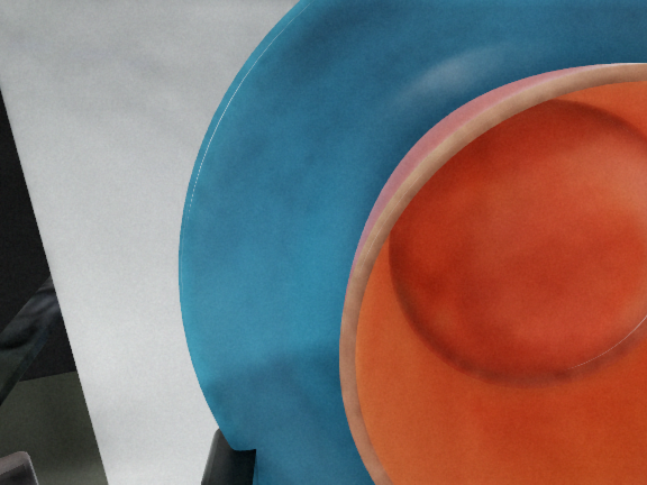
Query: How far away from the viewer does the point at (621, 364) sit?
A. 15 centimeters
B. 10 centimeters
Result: A
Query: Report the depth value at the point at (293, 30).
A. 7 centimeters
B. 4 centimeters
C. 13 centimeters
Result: C
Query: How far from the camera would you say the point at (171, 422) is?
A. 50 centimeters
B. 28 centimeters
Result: B
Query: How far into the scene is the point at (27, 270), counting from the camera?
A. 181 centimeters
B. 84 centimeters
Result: B
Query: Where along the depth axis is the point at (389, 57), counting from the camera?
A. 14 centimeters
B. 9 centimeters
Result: A
